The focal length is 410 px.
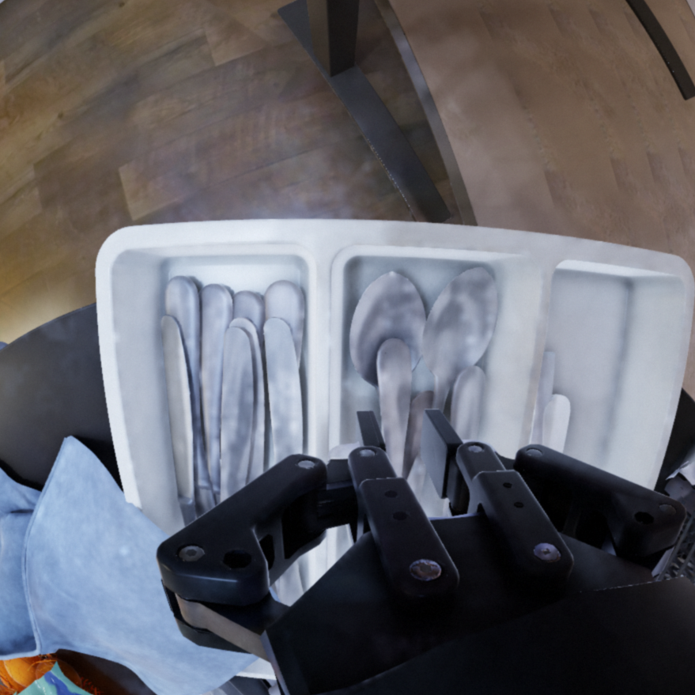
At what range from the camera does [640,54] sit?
785 mm

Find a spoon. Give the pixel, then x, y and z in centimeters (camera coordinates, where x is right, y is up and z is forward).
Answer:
(393, 371), at (2.2, -1.1, 19.8)

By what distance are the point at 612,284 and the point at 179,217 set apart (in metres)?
0.911

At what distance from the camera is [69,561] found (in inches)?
6.74

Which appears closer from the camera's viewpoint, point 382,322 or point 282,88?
point 382,322

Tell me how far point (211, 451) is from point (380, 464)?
5.07 inches

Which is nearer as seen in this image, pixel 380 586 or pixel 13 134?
pixel 380 586

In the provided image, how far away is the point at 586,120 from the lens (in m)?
0.839

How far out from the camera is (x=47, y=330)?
0.667ft

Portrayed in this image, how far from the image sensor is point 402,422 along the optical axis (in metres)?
0.205

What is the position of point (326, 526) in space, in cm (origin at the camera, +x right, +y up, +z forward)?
(-0.6, -5.3, 11.5)

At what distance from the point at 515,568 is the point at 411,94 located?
0.999m

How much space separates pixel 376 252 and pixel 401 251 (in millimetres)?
12

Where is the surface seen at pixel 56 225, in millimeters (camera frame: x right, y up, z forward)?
(-766, 324, 868)

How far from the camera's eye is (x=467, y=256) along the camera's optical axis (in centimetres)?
17.8

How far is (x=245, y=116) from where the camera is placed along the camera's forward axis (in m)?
0.835

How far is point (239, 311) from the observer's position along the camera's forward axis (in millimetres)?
196
